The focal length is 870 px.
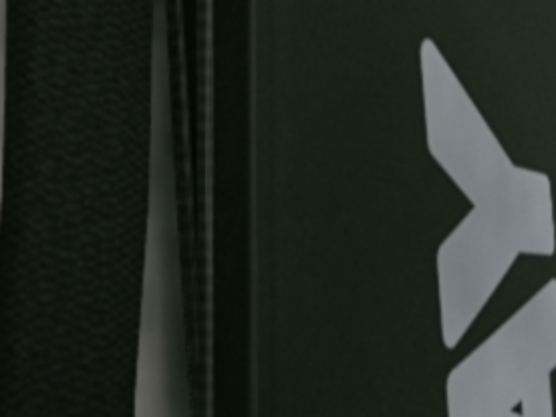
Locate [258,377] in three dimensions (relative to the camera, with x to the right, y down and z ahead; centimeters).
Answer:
(-0.3, 2.2, 11.6)

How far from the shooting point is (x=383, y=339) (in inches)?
5.31

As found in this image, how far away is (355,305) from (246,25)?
0.142 feet

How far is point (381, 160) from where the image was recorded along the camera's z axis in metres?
0.135

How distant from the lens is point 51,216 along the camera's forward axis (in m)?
0.109

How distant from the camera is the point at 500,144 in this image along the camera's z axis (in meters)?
0.165

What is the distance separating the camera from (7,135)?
107 millimetres

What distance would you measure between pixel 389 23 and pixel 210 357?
0.059m

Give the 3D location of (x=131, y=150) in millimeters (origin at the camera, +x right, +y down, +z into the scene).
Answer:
(-18, -7, 117)

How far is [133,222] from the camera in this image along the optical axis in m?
0.116

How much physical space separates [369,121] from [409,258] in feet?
0.078

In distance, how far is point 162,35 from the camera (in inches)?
5.01

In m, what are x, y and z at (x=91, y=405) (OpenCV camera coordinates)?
(-0.023, 0.025, 0.110)

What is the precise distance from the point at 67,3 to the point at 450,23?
68 millimetres

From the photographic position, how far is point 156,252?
123 millimetres

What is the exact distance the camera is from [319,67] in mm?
125

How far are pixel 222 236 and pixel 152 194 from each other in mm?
13
